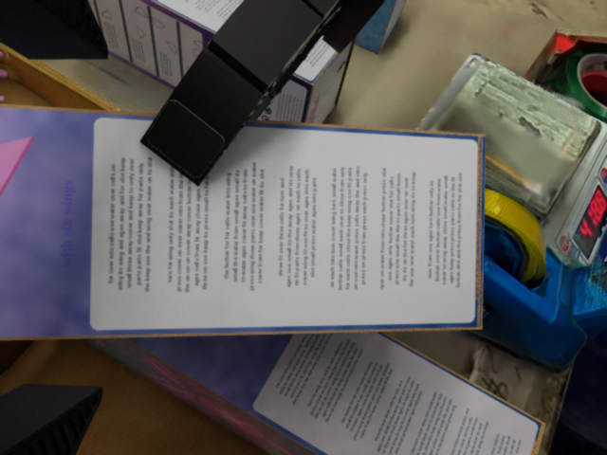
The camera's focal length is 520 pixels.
What is the depth value of the point at (569, 307) in m? Use a full sentence.
The point at (569, 307) appears at a camera distance of 0.413 m.

is the toy wand box seen at (392, 254) further away than 0.5 m from cam
no

If I drew a straight line from the toy wand box seen at (392, 254) to the point at (314, 55), how long would it be in m? Reply in plain English.
Straight-line distance, the toy wand box seen at (392, 254) to the point at (314, 55): 0.284 m.

Between the point at (468, 131) and the point at (569, 307), how far is it in m? Use a full sentence.
A string stretched from the point at (569, 307) to the point at (468, 131) would measure 0.171 m.

depth from camera for the point at (194, 139)
Use m. Use a full sentence.
The point at (194, 139) lies at roughly 0.190 m from the camera.

